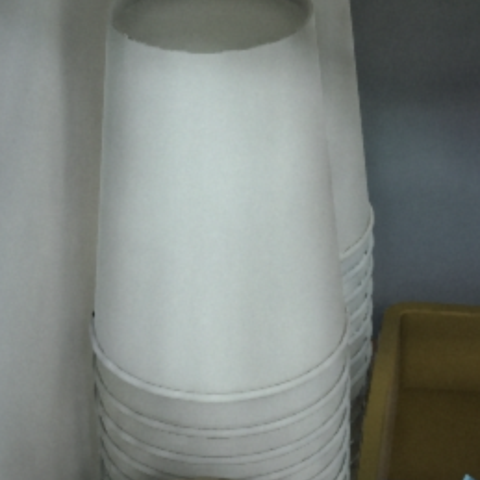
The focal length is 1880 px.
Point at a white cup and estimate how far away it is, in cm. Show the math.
Location: (217, 95)
Edges: (100, 185), (331, 185)
Span in the image = 331 - 100 = 231 px
Physical span ≈ 6.6 cm
Distance from the camera = focal length · physical span / span in the image = 1880 · 6.6 / 231 = 53.7 cm
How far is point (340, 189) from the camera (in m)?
0.616
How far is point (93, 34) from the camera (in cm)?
57.3
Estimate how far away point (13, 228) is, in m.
0.490
